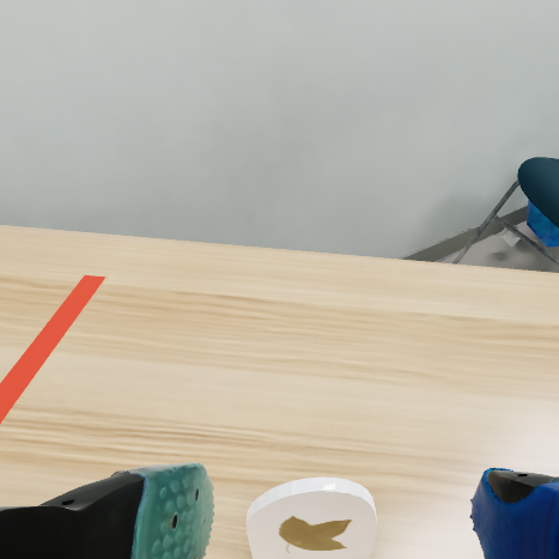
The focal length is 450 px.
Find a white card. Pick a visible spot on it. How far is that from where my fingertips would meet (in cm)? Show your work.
Where the fingertips would meet: pixel (344, 484), depth: about 11.7 cm
White card: pixel (332, 540), depth: about 21.7 cm
Ahead = object depth - fingertip depth = 21.7 - 11.7 = 10.0 cm
Right of the fingertips: about -0.4 cm
Down from the fingertips: about 6.5 cm
Total distance = sqrt(ahead^2 + right^2 + down^2) = sqrt(10.0^2 + (-0.4)^2 + 6.5^2) = 11.9 cm
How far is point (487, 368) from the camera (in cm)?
34.9
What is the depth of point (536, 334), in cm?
37.6
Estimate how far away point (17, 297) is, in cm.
38.4
